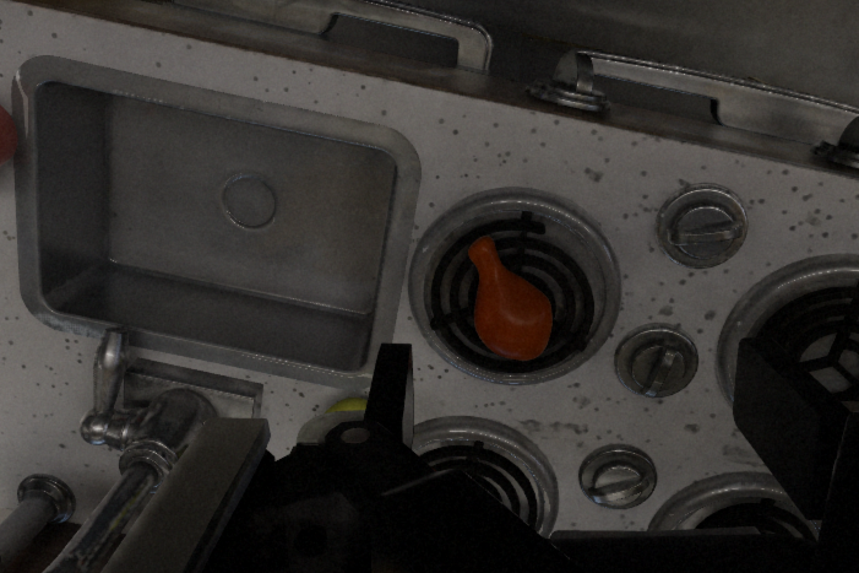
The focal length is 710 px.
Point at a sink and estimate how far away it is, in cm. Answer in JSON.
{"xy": [124, 156], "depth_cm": 51.4}
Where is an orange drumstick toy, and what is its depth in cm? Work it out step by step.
Position in the image: (503, 297)
Opposite edges: (475, 328), (525, 281)
Size in pixels = √((525 − 475)² + (328 − 281)²) = 69 px
True size ≈ 4.1 cm
Depth = focal length × true size ÷ size in pixels = 710 × 4.1 ÷ 69 = 42.2 cm
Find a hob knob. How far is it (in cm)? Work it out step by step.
Position in the image: (657, 369)
Opposite edges: (633, 378), (683, 353)
Size in pixels = √((683 − 633)² + (378 − 353)²) = 56 px
True size ≈ 3.5 cm
Depth = focal length × true size ÷ size in pixels = 710 × 3.5 ÷ 56 = 44.4 cm
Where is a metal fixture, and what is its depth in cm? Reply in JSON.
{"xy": [575, 79], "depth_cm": 44.0}
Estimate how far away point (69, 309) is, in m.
0.488
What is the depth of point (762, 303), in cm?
43.3
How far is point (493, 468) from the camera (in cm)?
49.0
